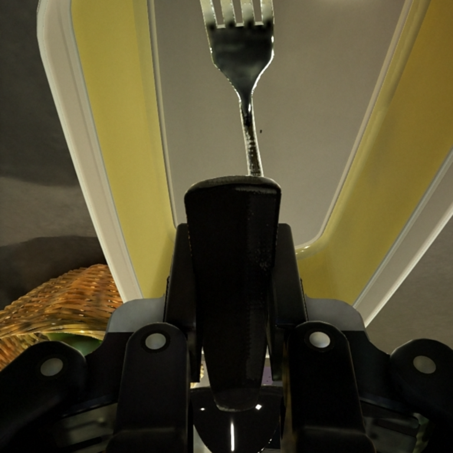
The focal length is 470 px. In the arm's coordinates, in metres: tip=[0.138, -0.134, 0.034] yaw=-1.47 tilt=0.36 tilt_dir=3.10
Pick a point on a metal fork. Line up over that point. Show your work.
Metal fork: pixel (239, 48)
Going straight down, the gripper lands at: (243, 61)
Error right in the picture ≈ -0.002 m
Error up in the picture ≈ 0.004 m
Picture right, in the arm's axes = (cos(yaw), sin(yaw)) = (cos(-1.47), sin(-1.47)) = (0.101, -0.995)
Picture up, in the arm's axes = (-sin(yaw), cos(yaw)) = (0.995, 0.101)
Move = error right × picture right + error up × picture up = -0.002 × (0.101, -0.995) + 0.004 × (0.995, 0.101) = (0.004, 0.002) m
Target = tip + move = (0.138, -0.134) + (0.004, 0.002) = (0.142, -0.132) m
Length of the move = √(0.004² + 0.002²) = 0.004 m
Lined up before the move (within 0.02 m)? 0.004 < 0.02, so yes
